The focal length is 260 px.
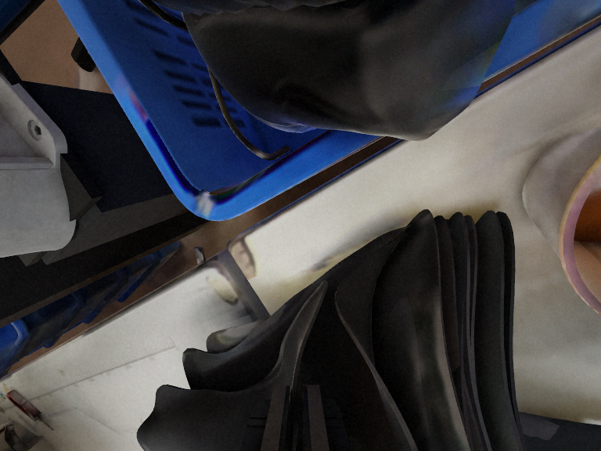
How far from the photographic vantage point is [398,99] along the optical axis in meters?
0.096

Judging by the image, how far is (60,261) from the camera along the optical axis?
580 millimetres

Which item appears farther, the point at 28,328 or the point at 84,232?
the point at 28,328

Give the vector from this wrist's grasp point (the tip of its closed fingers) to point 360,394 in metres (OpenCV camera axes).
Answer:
(0.031, 0.007, 0.027)

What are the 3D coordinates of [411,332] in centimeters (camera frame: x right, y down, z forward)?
(4.7, 4.5, 10.9)

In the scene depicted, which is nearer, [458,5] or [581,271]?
[458,5]

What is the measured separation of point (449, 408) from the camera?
86mm

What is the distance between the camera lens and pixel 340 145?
147mm

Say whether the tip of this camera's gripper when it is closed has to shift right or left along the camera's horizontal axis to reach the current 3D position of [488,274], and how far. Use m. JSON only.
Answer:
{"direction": "right", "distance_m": 0.088}

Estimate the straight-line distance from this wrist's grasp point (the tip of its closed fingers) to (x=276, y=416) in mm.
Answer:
20

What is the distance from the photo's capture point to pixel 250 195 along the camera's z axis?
0.174 metres

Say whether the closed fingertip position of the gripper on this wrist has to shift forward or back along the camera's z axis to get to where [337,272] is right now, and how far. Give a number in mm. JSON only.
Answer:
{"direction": "forward", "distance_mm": 73}

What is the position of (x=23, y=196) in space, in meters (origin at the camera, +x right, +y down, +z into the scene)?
(-0.230, -0.024, 0.215)

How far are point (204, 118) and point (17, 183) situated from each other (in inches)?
6.20

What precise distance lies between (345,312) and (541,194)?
0.330 ft

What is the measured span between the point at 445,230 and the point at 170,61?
258mm

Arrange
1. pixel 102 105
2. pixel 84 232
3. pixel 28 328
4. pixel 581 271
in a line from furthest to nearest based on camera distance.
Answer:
1. pixel 28 328
2. pixel 102 105
3. pixel 84 232
4. pixel 581 271

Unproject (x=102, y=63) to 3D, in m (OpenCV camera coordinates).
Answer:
(-0.138, -0.113, 0.180)

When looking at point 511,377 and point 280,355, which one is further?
point 280,355

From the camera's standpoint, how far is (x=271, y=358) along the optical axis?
0.178 metres

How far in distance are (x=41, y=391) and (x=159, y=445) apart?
1.464 feet

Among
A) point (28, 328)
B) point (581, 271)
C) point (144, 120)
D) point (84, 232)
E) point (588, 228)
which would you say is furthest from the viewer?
point (28, 328)

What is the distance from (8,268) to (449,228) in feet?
2.483

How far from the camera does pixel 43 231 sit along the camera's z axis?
0.239m

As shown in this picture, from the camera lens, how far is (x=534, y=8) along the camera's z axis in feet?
0.355

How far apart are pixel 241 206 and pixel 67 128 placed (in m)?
0.220

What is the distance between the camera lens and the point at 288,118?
136mm
